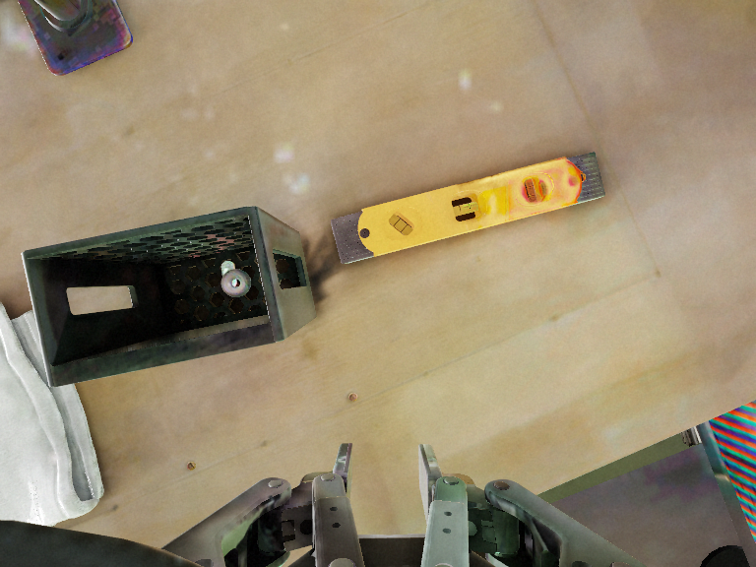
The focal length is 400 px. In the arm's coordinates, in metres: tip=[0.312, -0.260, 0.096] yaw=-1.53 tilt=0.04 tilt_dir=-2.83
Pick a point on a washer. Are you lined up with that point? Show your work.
Washer: at (234, 291)
Spot straight below the gripper: (380, 380)
Gap right in the picture: about -0.127 m
Gap up in the picture: about 0.080 m
Picture right, in the arm's axes = (cos(yaw), sin(yaw)) = (cos(-1.53), sin(-1.53)) = (0.041, -0.999)
Picture up, in the arm's axes = (-sin(yaw), cos(yaw)) = (0.999, 0.041)
Move = gap right * picture right + gap up * picture up = -0.127 * (0.041, -0.999) + 0.080 * (0.999, 0.041) = (0.075, 0.130) m
Target = tip + move = (0.312, -0.260) + (0.075, 0.130) = (0.387, -0.130) m
Distance to move = sqrt(0.075^2 + 0.130^2) = 0.150 m
Lined up (within 0.02 m)? 0.150 >= 0.02, so no
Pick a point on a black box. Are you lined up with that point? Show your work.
Black box: at (161, 329)
Spot straight below the gripper: (380, 380)
Gap right in the picture: about -0.187 m
Gap up in the picture: about 0.049 m
Picture right, in the arm's axes = (cos(yaw), sin(yaw)) = (cos(-1.53), sin(-1.53)) = (0.041, -0.999)
Picture up, in the arm's axes = (-sin(yaw), cos(yaw)) = (0.999, 0.041)
Move = gap right * picture right + gap up * picture up = -0.187 * (0.041, -0.999) + 0.049 * (0.999, 0.041) = (0.041, 0.189) m
Target = tip + move = (0.312, -0.260) + (0.041, 0.189) = (0.353, -0.071) m
Distance to move = sqrt(0.041^2 + 0.189^2) = 0.193 m
Lined up (within 0.02 m)? 0.193 >= 0.02, so no
